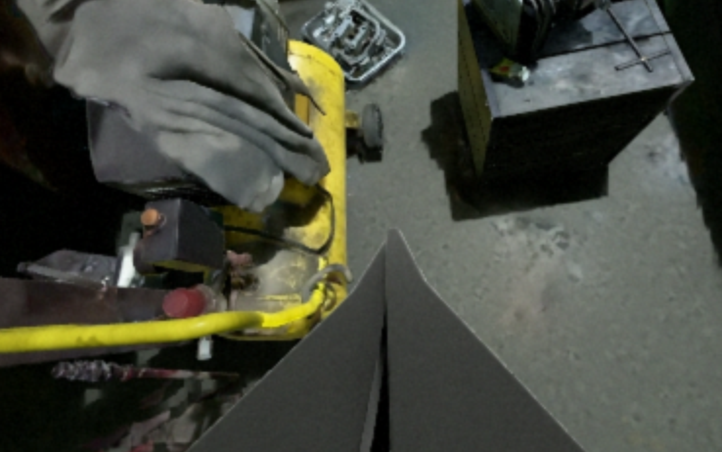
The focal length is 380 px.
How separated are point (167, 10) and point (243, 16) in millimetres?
124

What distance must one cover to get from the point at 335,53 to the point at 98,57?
600 millimetres

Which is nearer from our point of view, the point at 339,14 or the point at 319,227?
the point at 319,227

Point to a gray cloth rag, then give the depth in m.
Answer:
(202, 116), 0.409 m

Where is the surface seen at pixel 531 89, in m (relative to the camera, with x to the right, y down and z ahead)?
(0.258, -0.208, 0.514)

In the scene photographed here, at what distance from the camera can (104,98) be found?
0.402 metres

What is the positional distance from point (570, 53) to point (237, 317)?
56.2 cm

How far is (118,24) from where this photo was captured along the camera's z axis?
0.376m

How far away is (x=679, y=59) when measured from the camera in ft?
1.531

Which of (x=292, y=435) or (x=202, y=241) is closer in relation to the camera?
(x=292, y=435)

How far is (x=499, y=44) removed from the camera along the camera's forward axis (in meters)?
0.540

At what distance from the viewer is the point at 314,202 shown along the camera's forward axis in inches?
25.67

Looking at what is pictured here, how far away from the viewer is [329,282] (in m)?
0.649

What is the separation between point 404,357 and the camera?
0.052 meters

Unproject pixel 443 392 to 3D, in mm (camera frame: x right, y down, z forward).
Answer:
(10, 18, 46)

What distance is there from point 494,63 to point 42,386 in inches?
46.24

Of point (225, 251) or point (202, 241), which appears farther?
point (225, 251)

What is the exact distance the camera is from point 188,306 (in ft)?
1.535

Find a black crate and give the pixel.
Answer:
[523, 116]
